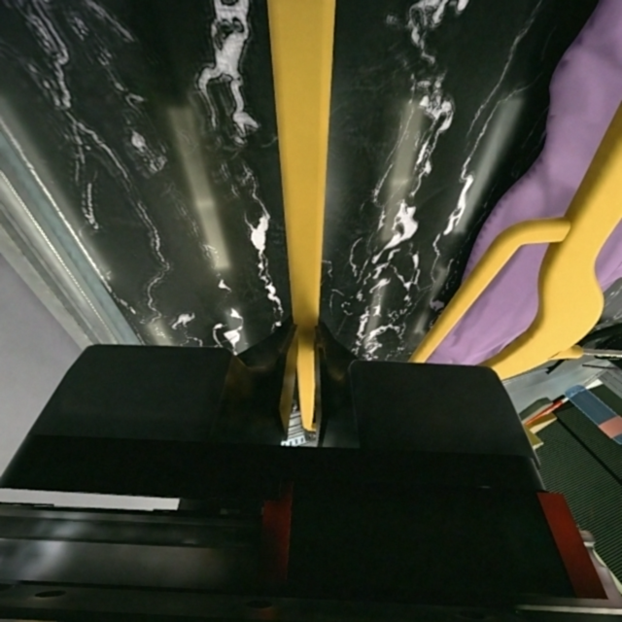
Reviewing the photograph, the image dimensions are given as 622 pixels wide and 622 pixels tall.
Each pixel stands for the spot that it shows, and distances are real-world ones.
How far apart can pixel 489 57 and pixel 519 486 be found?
0.788 feet

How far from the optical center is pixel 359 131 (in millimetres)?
171

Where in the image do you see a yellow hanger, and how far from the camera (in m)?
[568,292], 0.099 m

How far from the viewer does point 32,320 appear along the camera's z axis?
211 mm

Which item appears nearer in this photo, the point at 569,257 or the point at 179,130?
the point at 569,257

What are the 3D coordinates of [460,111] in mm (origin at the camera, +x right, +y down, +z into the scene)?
(102, -136, 181)

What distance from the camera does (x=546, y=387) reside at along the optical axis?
0.775 meters

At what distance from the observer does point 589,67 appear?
0.484 ft

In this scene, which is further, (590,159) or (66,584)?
(590,159)

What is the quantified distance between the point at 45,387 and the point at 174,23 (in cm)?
25.9

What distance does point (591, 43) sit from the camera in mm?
143

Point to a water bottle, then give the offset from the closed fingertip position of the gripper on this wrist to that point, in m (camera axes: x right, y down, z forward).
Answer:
(605,413), offset (0.892, 0.307, 0.655)

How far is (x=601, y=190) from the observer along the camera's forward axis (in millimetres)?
68

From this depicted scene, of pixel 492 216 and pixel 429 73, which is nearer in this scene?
pixel 429 73

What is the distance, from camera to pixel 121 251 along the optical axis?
0.176 m

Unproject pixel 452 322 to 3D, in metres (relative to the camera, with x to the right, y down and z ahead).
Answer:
(0.064, 0.005, 0.120)

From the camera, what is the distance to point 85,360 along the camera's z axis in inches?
1.41

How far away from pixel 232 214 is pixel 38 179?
0.326ft

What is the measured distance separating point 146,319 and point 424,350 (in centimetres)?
21.0
